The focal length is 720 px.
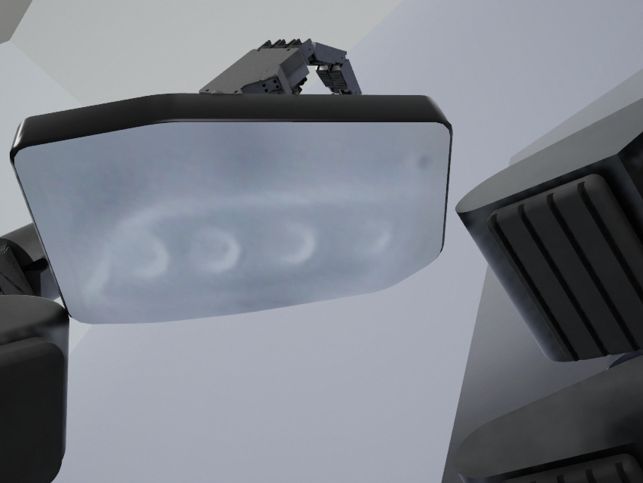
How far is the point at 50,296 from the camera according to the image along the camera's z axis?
2.079 feet

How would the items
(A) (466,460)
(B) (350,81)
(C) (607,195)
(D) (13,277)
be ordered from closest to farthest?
(C) (607,195)
(A) (466,460)
(D) (13,277)
(B) (350,81)

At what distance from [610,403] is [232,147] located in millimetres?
56

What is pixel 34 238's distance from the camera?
2.058 ft

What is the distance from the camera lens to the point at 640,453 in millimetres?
80

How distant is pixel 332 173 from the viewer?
86mm

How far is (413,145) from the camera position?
3.40 inches

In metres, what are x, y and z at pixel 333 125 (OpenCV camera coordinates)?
(0.001, -0.013, 0.083)

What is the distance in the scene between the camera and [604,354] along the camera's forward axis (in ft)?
0.271

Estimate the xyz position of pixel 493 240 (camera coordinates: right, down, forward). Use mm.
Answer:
(21, 0, 86)

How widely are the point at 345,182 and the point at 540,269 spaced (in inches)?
0.98

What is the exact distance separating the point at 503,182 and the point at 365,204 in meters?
0.017

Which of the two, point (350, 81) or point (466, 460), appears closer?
point (466, 460)

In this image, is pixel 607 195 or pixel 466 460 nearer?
pixel 607 195

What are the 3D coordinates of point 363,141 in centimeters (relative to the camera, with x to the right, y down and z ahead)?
(0.5, -1.2, 8.5)

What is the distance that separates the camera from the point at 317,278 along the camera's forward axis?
0.096 meters

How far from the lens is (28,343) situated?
8.3 cm

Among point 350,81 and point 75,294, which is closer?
point 75,294

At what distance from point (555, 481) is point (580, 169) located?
3.6 centimetres

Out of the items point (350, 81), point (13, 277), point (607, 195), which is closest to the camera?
point (607, 195)

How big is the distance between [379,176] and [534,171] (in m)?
0.018

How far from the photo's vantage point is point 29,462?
0.279 feet
